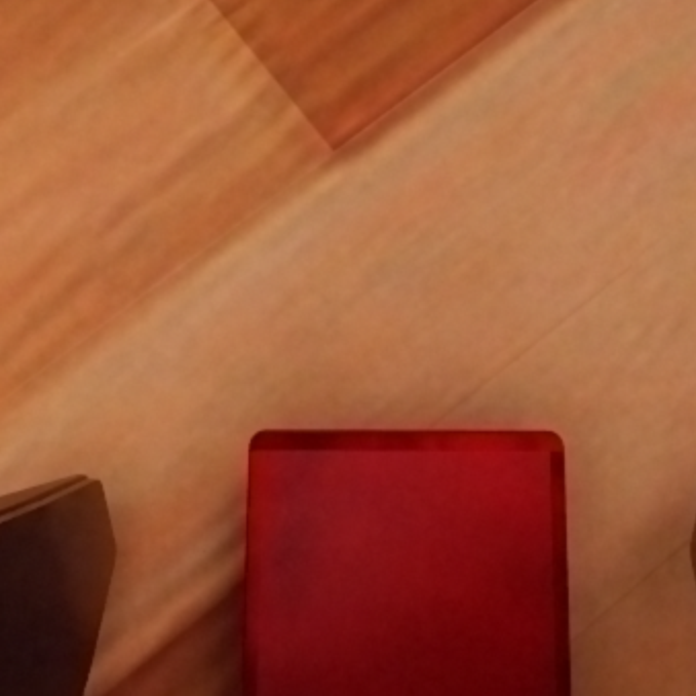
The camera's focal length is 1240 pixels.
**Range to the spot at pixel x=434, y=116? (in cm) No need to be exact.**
15 cm.

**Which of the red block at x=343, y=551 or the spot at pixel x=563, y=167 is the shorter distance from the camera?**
The red block at x=343, y=551, by the look of it.

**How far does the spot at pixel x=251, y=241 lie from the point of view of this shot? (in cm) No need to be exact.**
Around 15 cm.

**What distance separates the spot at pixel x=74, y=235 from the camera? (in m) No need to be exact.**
Looks like 0.15 m.

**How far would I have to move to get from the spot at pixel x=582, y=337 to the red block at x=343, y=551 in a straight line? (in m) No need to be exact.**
Estimated: 0.05 m.

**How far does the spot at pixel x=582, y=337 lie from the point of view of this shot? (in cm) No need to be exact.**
About 14 cm from the camera.

